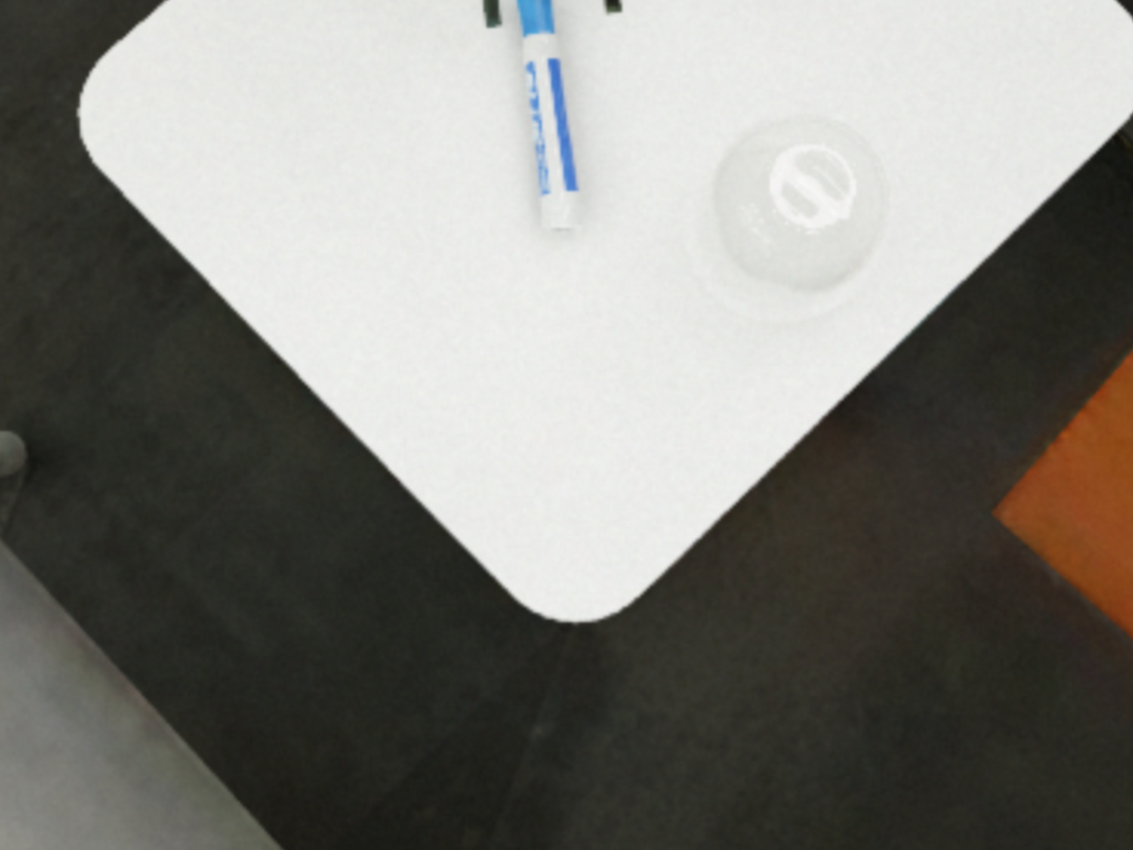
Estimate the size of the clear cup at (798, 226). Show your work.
Actual size ≈ 8.3 cm
Endpoints: (717, 145), (858, 286)
Size in the image = √((858 - 717)² + (286 - 145)²) = 199 px
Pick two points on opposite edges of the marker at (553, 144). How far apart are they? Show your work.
Actual size ≈ 9.4 cm
Endpoints: (540, 34), (564, 230)
Size in the image = √((564 - 540)² + (230 - 34)²) = 197 px
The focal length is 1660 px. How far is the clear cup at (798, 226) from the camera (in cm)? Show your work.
Depth = focal length · actual size / size in the image = 1660 · 8.3 / 199 = 69.2 cm
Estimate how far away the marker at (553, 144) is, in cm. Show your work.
Depth = focal length · actual size / size in the image = 1660 · 9.4 / 197 = 79.2 cm
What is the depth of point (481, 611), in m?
1.354
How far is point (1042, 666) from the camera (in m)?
1.343
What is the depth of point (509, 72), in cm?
79.3
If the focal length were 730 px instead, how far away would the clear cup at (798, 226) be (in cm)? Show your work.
Depth = focal length · actual size / size in the image = 730 · 8.3 / 199 = 30.4 cm
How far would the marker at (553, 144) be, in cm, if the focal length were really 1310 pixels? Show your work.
Depth = focal length · actual size / size in the image = 1310 · 9.4 / 197 = 62.5 cm
